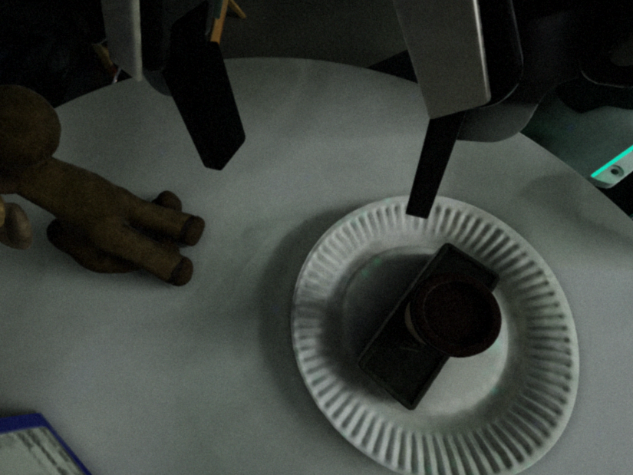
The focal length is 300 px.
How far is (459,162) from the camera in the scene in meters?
0.328

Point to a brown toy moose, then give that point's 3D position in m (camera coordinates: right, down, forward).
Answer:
[97,214], at (-0.171, -0.018, 0.224)

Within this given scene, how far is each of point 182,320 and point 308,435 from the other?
0.150 metres

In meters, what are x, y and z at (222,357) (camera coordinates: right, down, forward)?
(-0.086, 0.108, 0.267)

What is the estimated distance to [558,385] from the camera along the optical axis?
0.786 feet

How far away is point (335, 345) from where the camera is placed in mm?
266

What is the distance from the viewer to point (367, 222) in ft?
0.951

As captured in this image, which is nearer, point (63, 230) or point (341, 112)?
point (63, 230)

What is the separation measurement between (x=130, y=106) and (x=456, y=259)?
0.423 m

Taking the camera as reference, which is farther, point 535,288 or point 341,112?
point 341,112

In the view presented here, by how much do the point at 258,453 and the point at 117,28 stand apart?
0.281m

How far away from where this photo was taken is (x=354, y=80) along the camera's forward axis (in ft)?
1.235

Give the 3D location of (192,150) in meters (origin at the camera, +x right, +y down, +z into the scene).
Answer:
(-0.149, -0.104, 0.351)

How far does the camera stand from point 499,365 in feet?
0.840

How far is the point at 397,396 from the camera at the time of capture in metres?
0.223

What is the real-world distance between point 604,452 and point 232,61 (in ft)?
1.750

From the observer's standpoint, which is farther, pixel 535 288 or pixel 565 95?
pixel 565 95

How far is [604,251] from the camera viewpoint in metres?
0.289
